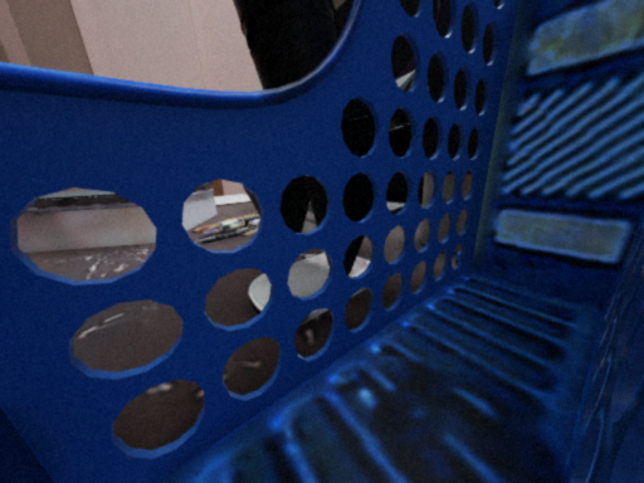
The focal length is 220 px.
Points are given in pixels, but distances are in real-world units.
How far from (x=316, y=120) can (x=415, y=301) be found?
0.131 m

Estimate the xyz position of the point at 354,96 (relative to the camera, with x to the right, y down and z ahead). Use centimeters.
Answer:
(1.2, -5.6, 8.4)

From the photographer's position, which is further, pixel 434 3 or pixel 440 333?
pixel 434 3

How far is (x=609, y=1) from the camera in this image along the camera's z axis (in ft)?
0.383

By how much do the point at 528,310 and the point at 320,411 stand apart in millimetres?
150

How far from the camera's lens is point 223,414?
0.080m

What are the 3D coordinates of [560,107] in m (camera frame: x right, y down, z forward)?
(0.152, -0.086, 0.139)

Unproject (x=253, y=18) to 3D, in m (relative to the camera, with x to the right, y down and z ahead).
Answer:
(-0.039, -0.127, 0.124)

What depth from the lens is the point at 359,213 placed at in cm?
14.0

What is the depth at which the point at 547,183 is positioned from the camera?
0.494 ft

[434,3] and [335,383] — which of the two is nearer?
[335,383]

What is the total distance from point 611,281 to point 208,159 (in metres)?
0.234

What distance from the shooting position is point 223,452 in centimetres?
7.8

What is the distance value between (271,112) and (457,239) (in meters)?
0.164

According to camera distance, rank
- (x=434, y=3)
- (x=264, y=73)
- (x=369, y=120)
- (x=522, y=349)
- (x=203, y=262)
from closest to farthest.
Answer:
(x=203, y=262)
(x=522, y=349)
(x=264, y=73)
(x=369, y=120)
(x=434, y=3)

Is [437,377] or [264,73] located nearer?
[437,377]

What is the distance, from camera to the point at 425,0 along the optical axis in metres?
0.096

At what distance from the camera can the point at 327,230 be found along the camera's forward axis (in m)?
0.090

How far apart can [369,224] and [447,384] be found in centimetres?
8.1

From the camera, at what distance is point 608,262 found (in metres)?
0.137

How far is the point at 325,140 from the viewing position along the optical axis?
8.0cm

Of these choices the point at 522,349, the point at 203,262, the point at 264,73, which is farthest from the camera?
the point at 264,73

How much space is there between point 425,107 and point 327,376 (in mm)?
143
